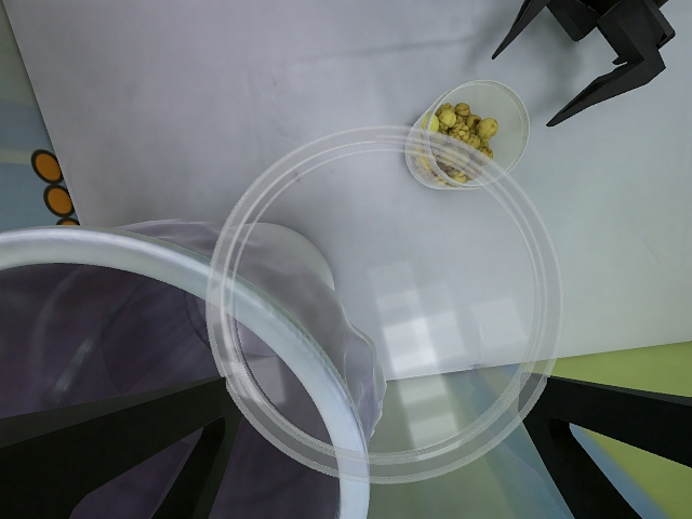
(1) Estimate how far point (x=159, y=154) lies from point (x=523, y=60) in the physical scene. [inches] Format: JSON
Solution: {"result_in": 18.5}
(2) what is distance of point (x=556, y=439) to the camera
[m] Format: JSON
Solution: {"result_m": 0.084}
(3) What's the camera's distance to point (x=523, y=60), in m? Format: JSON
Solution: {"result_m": 0.383}
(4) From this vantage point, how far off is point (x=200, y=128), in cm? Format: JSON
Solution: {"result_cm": 40.8}
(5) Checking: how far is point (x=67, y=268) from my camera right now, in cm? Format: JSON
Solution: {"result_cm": 20.8}
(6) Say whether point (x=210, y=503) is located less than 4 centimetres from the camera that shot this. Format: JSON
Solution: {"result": false}
